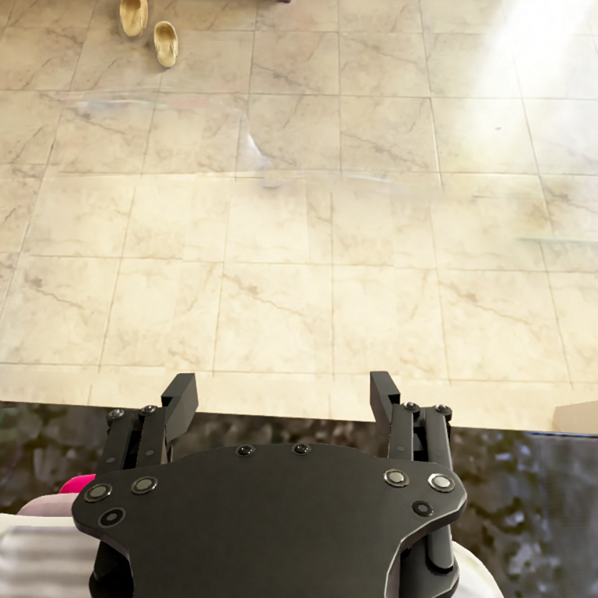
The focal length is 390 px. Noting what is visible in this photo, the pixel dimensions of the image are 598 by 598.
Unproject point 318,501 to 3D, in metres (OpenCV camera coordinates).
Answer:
(0.004, 0.045, 0.087)

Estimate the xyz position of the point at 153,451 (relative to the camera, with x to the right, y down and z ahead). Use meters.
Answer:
(-0.042, 0.044, 0.113)

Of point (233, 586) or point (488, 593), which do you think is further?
point (488, 593)

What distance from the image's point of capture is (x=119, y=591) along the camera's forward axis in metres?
0.09

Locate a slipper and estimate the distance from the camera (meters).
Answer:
(131,17), 1.538 meters

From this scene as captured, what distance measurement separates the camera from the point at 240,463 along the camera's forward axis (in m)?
0.10

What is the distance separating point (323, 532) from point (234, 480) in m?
0.03

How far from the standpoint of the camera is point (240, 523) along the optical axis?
0.08 metres

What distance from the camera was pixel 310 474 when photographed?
0.314 feet

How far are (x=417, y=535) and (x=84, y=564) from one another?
14.1 centimetres

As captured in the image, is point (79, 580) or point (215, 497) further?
point (79, 580)

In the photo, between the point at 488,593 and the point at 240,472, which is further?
the point at 488,593

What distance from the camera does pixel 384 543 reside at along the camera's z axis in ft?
0.25

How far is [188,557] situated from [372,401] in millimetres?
97

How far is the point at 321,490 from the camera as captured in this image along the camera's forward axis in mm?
91

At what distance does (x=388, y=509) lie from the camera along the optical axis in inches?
3.32

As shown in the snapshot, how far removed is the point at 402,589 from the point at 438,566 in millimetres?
11

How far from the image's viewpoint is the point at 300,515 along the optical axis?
84 mm
